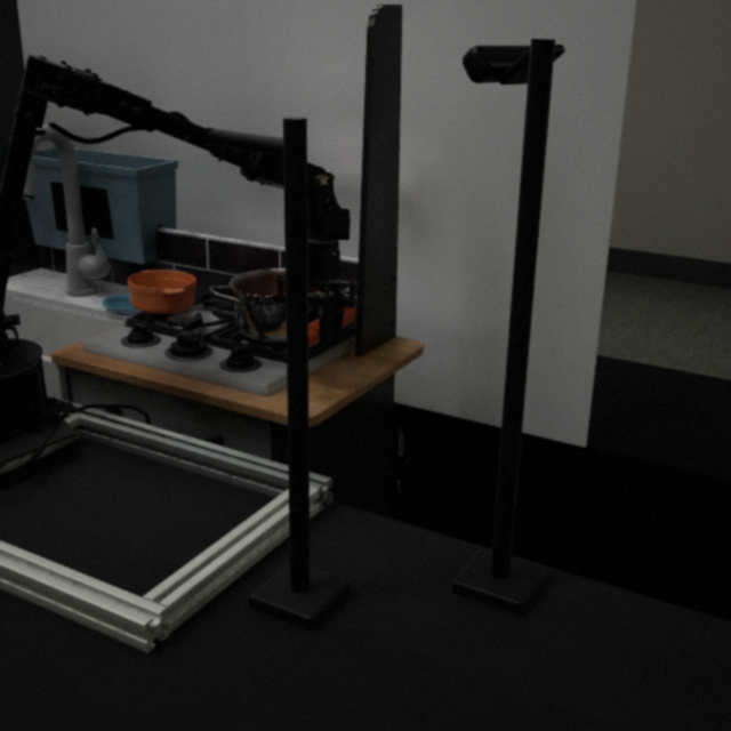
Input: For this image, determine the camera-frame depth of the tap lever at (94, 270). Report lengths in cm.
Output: ~136.5cm
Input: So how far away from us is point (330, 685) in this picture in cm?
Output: ~65.0cm
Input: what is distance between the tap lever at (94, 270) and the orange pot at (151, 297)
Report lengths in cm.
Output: ~20.1cm
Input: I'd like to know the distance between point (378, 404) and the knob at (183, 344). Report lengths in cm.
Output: ~27.9cm
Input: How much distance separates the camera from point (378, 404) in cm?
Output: ~125.3cm
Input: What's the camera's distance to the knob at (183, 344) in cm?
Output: ~114.0cm
